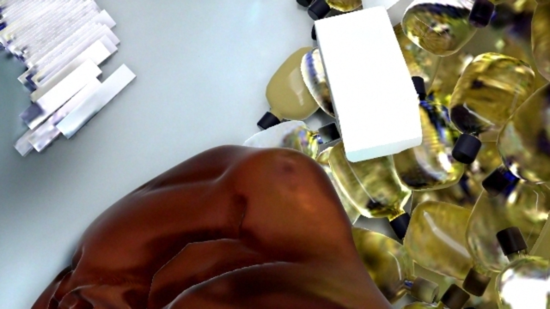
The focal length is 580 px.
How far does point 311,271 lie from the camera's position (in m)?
0.34

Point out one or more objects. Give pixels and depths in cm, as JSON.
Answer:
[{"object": "thin white rectangle", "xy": [92, 36], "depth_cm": 53.6}, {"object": "white insert card", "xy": [82, 114], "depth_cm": 51.5}]

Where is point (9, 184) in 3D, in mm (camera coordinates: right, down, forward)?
(-237, 26, 514)

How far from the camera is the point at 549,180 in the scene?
1.089 ft

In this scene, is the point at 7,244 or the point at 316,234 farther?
the point at 7,244

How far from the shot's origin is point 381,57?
0.38 meters

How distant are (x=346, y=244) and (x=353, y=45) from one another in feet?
0.44

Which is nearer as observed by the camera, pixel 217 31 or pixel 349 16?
pixel 349 16

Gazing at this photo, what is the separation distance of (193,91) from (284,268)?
22.1 cm

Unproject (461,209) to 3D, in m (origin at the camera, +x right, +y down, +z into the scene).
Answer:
(0.122, 0.036, 0.376)

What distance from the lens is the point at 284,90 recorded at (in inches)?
17.90

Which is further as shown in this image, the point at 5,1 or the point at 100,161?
the point at 5,1

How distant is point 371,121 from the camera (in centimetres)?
36.6

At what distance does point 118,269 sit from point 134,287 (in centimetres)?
1.6

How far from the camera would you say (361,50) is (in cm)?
39.1

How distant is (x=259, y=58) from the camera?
500mm

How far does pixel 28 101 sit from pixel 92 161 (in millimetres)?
101

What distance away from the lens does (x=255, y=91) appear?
489 millimetres
